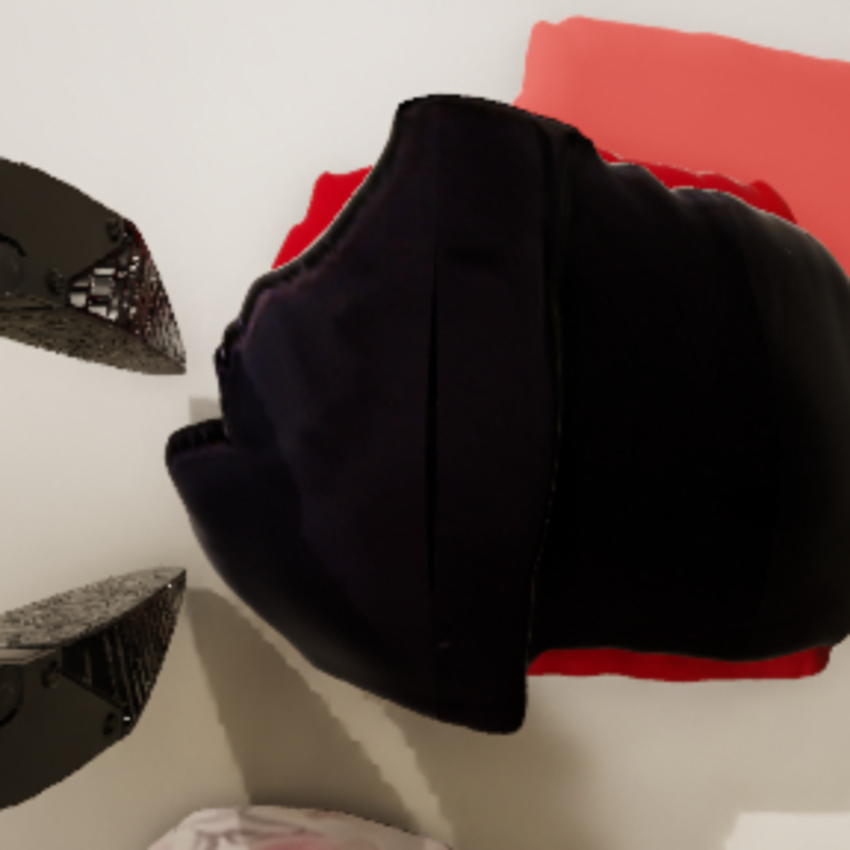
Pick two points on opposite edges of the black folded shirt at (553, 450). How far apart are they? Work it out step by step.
Actual size: about 13.7 cm
Edge pixels: (437, 719), (667, 189)
Size in the image = sqrt((667 - 437)^2 + (719 - 189)^2) = 578 px
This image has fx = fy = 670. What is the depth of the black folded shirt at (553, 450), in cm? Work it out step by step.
Depth = focal length * actual size / size in the image = 670 * 13.7 / 578 = 15.9 cm
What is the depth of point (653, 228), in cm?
16.3
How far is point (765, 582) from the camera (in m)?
0.15
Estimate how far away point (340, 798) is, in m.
0.20
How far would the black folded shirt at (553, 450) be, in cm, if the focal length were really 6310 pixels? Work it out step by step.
Depth = focal length * actual size / size in the image = 6310 * 13.7 / 578 = 149.6 cm
